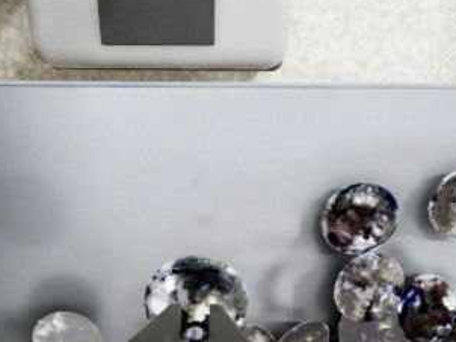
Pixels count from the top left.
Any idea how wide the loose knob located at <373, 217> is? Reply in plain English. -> The true width of the loose knob located at <373, 217> is 0.030 metres.
